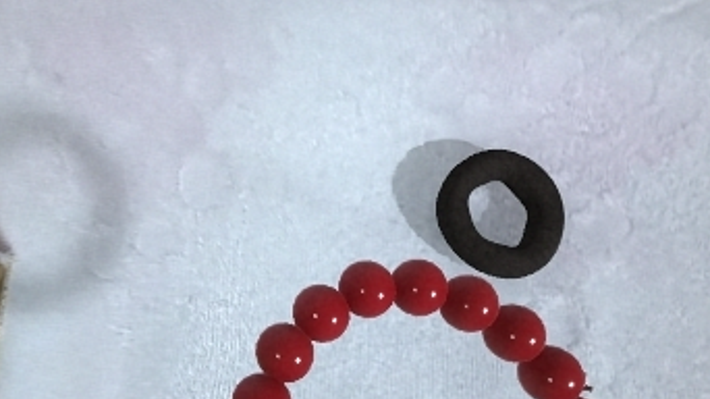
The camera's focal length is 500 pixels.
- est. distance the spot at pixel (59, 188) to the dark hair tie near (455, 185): 14.9 cm
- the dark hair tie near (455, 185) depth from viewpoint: 19.2 cm
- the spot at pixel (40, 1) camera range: 19.1 cm
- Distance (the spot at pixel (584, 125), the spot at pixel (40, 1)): 23.1 cm
